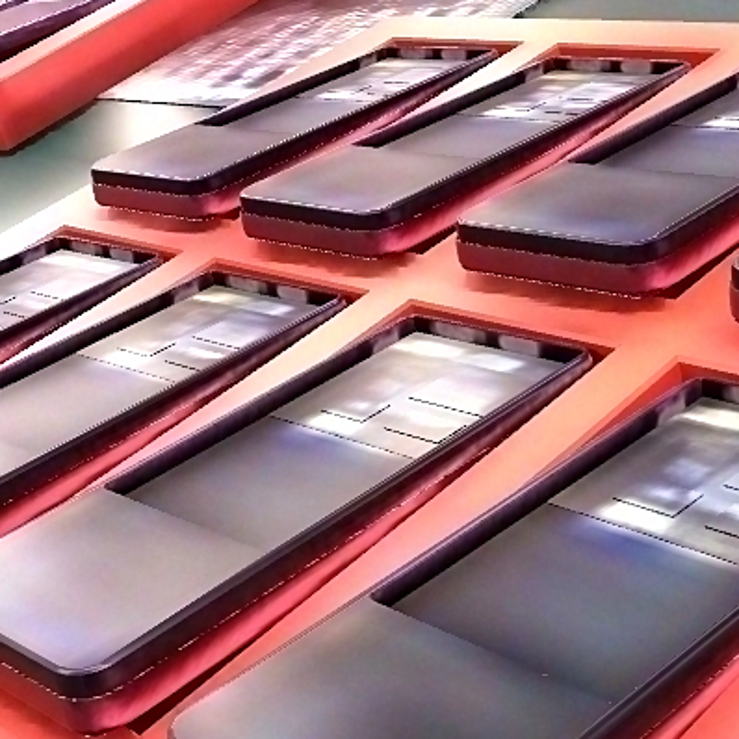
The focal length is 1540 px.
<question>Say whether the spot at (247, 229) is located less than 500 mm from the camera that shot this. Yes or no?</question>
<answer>yes</answer>
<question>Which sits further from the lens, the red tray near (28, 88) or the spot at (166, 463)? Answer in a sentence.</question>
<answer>Between the red tray near (28, 88) and the spot at (166, 463), the one that lies farther from the camera is the red tray near (28, 88).</answer>
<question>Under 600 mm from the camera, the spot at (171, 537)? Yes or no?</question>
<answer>yes</answer>
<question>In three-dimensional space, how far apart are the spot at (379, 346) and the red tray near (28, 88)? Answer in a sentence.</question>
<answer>The red tray near (28, 88) lies at a distance from the spot at (379, 346) of about 331 mm.</answer>
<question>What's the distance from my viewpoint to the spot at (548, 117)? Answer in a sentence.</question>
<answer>From the lens, the spot at (548, 117) is about 407 mm away.</answer>
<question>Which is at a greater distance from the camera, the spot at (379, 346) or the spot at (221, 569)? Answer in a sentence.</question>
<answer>Of the spot at (379, 346) and the spot at (221, 569), the one farther from the camera is the spot at (379, 346).</answer>
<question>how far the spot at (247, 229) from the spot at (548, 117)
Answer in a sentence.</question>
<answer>A string stretched from the spot at (247, 229) to the spot at (548, 117) would measure 88 mm.</answer>
